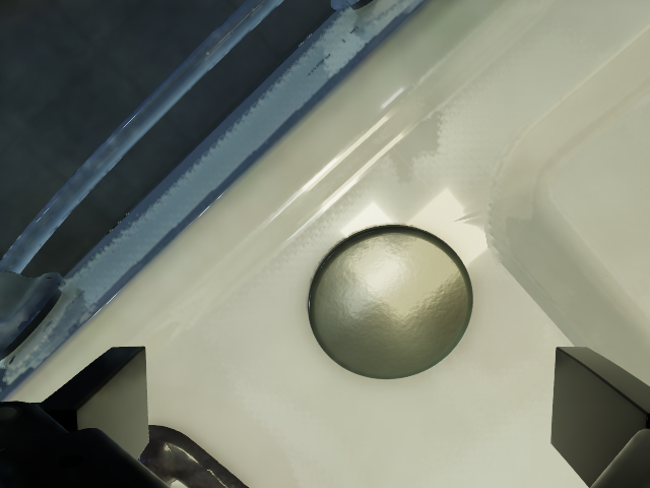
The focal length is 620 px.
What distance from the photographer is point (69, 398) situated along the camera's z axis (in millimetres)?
100

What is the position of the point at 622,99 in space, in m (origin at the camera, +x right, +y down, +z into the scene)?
(0.120, -0.059, 0.252)

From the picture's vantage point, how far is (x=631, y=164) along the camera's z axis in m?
0.264

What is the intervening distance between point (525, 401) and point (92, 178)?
0.284m

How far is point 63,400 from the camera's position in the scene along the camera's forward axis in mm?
99

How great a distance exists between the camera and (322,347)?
0.827 ft

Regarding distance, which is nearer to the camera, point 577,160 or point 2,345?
point 577,160

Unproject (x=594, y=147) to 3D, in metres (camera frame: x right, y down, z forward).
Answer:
(0.113, -0.040, 0.262)

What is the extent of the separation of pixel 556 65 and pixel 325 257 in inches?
4.29

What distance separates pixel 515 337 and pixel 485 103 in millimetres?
97

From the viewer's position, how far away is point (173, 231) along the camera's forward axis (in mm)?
244

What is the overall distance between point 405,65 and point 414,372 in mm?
122

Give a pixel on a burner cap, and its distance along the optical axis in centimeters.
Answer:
(364, 296), 24.4 centimeters

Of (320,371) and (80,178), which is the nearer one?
(320,371)

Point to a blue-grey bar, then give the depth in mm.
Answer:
(68, 200), 393 mm

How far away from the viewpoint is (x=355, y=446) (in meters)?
0.273

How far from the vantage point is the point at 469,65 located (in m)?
0.221

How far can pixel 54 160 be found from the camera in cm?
115.3

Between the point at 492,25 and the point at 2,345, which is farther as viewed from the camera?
the point at 2,345
